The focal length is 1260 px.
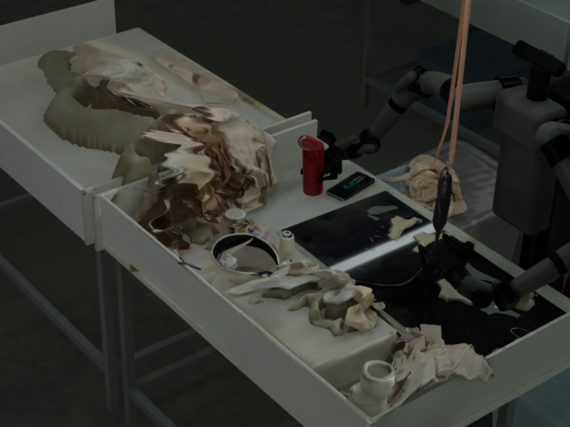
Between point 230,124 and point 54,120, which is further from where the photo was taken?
point 54,120

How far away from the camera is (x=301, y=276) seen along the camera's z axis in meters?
3.348

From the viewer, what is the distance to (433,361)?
2.994 m

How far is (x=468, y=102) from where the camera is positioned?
354.9cm

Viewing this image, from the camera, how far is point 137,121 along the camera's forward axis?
4127 mm

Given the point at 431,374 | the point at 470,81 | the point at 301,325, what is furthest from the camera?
the point at 470,81

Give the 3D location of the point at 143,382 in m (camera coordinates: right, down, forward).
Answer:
(-0.454, 0.544, 4.032)

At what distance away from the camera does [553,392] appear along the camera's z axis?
335.2 cm

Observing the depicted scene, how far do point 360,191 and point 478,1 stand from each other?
1493 millimetres

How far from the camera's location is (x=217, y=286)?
344.3 cm

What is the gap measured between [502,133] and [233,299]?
0.913m

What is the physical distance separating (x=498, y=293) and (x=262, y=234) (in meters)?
0.760

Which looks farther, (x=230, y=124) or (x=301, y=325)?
(x=230, y=124)

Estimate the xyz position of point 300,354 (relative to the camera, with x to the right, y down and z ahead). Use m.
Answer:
(0.037, 0.348, 3.091)

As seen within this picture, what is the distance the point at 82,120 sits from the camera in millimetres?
4175

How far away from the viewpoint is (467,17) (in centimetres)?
324.1

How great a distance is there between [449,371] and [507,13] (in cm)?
241.0
